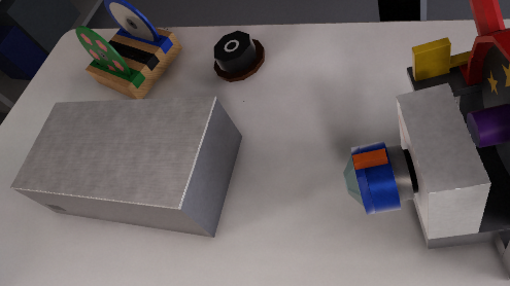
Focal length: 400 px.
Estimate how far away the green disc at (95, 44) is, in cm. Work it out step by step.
True size ≈ 10.8 cm
Endpoints: (77, 27), (125, 74)
Size in the image = √((125 - 77)² + (74 - 27)²) = 67 px
Distance from the camera = focal length · true size / size in the image = 400 · 10.8 / 67 = 64.5 cm
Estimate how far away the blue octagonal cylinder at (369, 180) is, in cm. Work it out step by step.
True size ≈ 6.4 cm
Endpoints: (361, 145), (377, 212)
Size in the image = √((377 - 361)² + (212 - 145)²) = 69 px
Distance from the camera = focal length · true size / size in the image = 400 · 6.4 / 69 = 37.1 cm
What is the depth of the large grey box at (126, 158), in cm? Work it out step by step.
True size ≈ 17.3 cm
Endpoints: (116, 222), (136, 98)
Size in the image = √((136 - 116)² + (222 - 98)²) = 126 px
Distance from the camera = focal length · true size / size in the image = 400 · 17.3 / 126 = 54.9 cm
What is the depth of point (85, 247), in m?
0.587
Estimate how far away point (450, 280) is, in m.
0.379
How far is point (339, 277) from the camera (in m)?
0.422
